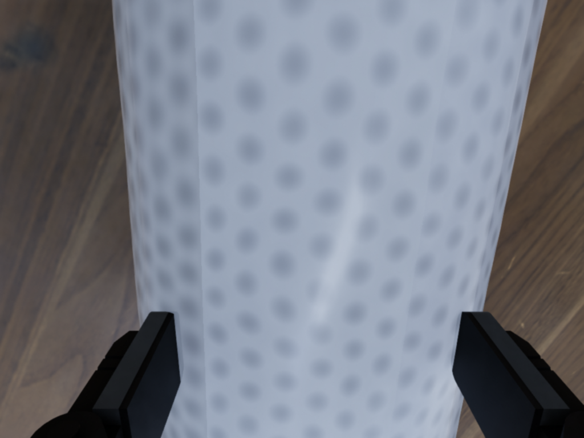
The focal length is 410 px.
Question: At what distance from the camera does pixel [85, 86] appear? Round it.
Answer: 19 centimetres, roughly.

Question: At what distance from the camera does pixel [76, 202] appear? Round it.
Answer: 20 centimetres, roughly.

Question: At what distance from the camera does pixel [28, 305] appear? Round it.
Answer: 22 centimetres, roughly.

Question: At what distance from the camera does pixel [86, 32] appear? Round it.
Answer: 18 centimetres, roughly.

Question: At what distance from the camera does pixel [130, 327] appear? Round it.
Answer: 23 centimetres, roughly.

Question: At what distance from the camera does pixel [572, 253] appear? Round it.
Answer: 25 centimetres, roughly.

